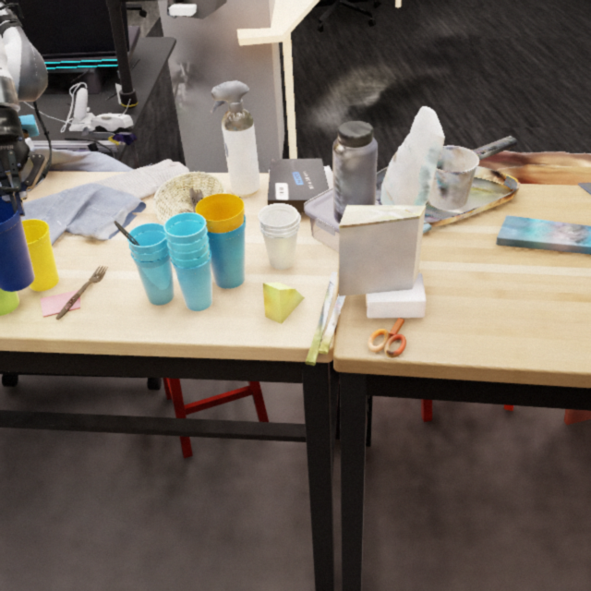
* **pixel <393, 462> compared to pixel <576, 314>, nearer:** Pixel <576, 314>
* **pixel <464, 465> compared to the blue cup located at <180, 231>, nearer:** The blue cup located at <180, 231>
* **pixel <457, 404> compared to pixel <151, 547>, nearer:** Pixel <151, 547>
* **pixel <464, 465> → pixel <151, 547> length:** 0.97 m
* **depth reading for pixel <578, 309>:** 1.32 m
